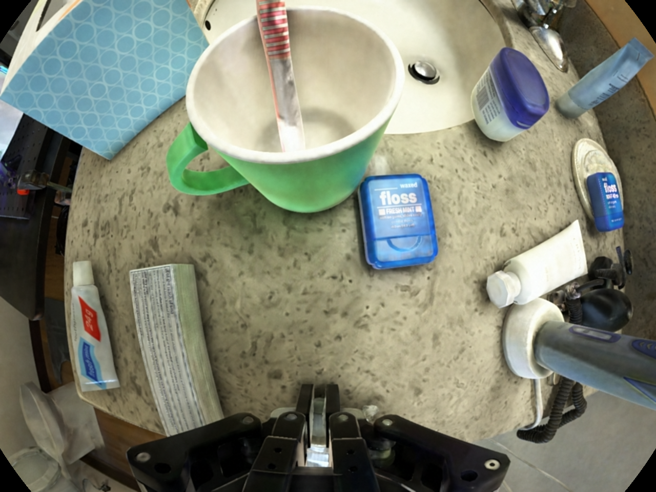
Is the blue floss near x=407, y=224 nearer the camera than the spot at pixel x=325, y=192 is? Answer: no
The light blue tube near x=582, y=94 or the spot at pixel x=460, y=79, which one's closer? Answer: The light blue tube near x=582, y=94, it seems.
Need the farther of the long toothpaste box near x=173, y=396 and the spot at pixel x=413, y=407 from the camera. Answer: the spot at pixel x=413, y=407
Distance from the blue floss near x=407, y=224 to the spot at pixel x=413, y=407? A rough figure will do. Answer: Close to 12 cm.
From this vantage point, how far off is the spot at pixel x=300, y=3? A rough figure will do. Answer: I'd say 30 cm.
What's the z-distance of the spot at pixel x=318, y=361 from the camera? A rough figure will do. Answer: I'd say 15 cm.
